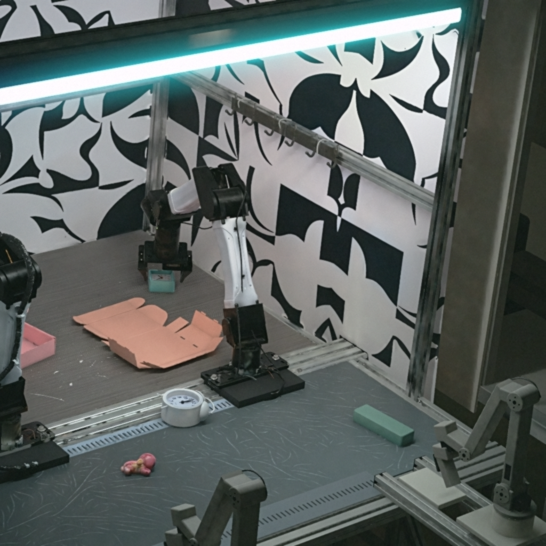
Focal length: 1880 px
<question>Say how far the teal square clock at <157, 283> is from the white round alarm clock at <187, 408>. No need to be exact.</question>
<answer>0.6 m</answer>
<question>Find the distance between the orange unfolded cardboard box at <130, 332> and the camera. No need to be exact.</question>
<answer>4.3 m</answer>
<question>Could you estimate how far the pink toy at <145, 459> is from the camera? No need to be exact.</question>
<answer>3.7 m</answer>
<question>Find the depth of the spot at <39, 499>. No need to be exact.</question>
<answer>3.6 m</answer>
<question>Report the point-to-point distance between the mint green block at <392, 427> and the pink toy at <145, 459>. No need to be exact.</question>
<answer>0.5 m</answer>
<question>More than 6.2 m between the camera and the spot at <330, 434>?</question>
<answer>no</answer>
